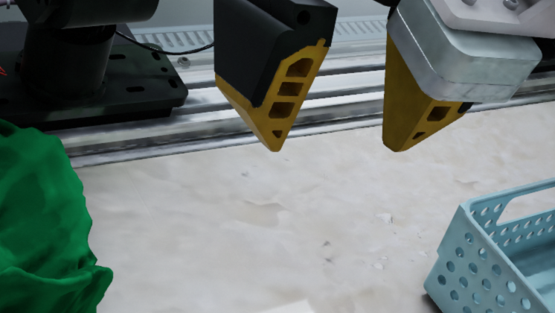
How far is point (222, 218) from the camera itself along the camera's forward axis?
0.663m

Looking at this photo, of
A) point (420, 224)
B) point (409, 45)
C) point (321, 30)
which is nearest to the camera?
point (409, 45)

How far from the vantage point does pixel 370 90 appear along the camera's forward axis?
869mm

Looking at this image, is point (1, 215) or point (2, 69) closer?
point (1, 215)

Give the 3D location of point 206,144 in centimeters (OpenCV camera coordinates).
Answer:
(-6.0, -1.0, 75.1)

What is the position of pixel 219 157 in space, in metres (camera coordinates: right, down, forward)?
(-0.047, 0.001, 0.712)

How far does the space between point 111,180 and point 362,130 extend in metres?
0.252

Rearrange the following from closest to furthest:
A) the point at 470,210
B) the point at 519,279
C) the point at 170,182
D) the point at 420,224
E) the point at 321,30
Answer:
the point at 321,30 → the point at 519,279 → the point at 470,210 → the point at 170,182 → the point at 420,224

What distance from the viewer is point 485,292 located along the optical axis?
2.013 ft

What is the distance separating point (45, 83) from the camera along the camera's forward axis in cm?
65.1

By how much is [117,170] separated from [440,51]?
408mm

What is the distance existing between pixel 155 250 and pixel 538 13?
37.6 cm

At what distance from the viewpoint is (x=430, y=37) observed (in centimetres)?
30.4

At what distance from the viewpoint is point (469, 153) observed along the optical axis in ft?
2.729

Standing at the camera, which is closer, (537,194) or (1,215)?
(1,215)

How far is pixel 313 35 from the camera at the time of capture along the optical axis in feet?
1.129

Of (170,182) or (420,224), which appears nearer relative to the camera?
(170,182)

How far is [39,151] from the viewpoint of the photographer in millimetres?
589

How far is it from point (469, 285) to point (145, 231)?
0.233 m

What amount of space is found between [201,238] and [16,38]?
23.4cm

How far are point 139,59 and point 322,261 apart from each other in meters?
0.229

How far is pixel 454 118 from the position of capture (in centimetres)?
41.8

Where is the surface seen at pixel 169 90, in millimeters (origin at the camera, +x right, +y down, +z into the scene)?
(-87, -54, 719)
